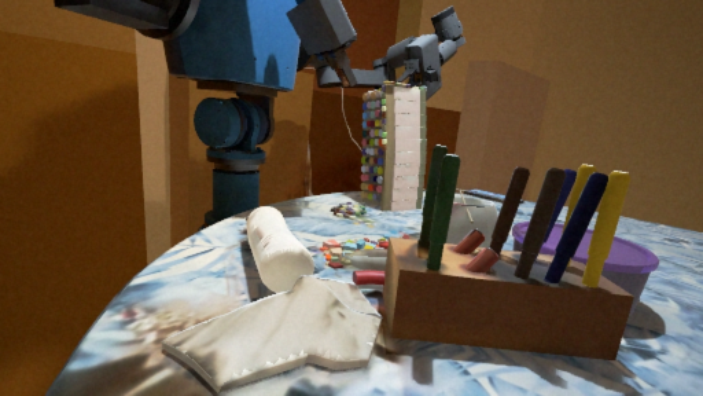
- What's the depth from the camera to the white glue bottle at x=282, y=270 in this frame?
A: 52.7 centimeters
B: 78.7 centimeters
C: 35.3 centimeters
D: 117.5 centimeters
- C
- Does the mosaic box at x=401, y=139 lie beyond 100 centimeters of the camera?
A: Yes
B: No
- B
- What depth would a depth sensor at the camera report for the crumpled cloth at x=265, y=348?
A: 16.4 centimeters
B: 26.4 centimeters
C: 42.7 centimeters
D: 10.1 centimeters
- B
